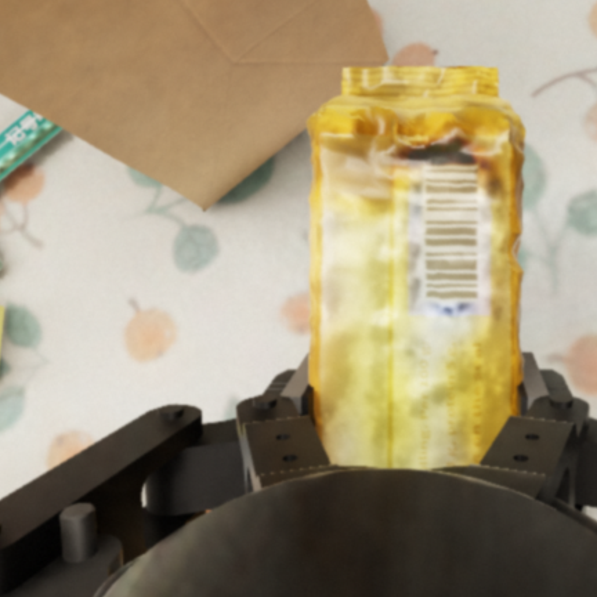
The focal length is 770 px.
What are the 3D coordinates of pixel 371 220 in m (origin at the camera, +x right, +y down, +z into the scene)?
(0.017, -0.018, 0.178)

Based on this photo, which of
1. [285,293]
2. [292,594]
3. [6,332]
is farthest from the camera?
[6,332]

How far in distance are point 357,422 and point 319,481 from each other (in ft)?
0.334

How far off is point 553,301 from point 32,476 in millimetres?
237

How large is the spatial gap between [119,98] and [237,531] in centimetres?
20.4

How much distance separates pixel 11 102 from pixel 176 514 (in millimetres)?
281

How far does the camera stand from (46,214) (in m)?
0.379

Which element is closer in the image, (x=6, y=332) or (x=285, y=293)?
(x=285, y=293)

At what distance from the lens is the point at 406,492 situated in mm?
74

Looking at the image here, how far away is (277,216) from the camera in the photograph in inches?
13.85

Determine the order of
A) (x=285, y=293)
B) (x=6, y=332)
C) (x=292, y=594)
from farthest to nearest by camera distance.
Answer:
(x=6, y=332), (x=285, y=293), (x=292, y=594)

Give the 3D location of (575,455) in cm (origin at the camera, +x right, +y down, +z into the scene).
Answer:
(5.2, 3.0, 14.1)

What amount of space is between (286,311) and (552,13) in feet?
0.592

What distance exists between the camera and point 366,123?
0.179m

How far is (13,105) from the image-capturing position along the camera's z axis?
0.388 meters

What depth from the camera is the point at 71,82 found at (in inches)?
9.10

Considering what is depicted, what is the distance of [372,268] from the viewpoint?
0.178 m

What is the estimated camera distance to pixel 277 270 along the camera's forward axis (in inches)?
13.76

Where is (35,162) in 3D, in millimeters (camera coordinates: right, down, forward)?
(-119, -64, 383)

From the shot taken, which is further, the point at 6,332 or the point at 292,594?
the point at 6,332

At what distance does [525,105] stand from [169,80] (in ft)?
0.515

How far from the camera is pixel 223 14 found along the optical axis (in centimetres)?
25.6
